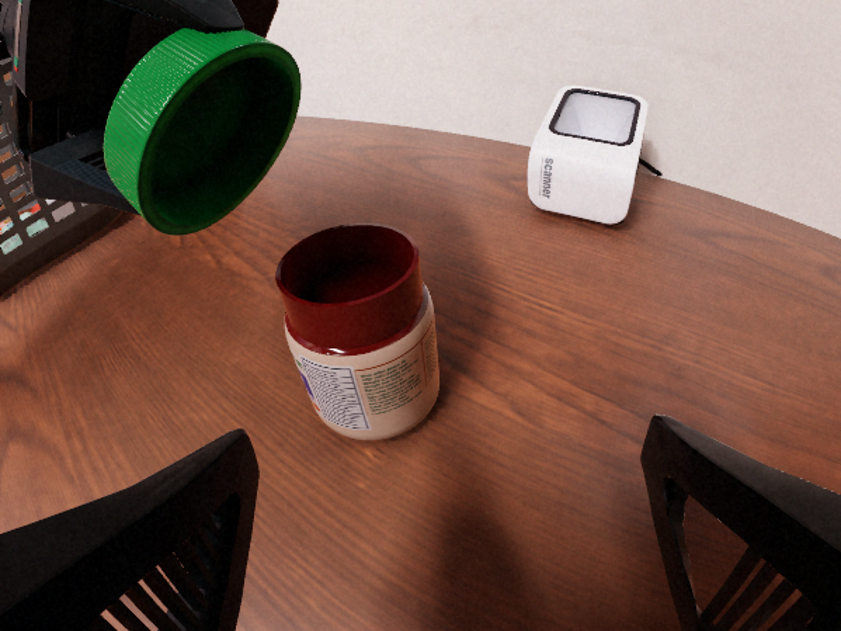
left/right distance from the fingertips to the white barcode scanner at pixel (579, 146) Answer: right by 11.1 cm
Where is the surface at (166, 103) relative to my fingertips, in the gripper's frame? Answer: left by 6.7 cm; up by 7.9 cm; forward by 2.7 cm
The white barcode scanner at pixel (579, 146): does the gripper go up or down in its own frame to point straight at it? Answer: up
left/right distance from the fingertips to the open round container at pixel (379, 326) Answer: left by 2.3 cm
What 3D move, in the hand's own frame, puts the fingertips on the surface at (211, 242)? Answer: left by 21.0 cm; down by 3.0 cm; forward by 28.2 cm
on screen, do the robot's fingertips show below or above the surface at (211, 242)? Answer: below
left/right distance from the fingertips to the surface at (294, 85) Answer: left by 4.9 cm
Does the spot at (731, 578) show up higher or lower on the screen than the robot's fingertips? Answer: lower
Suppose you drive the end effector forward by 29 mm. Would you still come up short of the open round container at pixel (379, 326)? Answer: yes
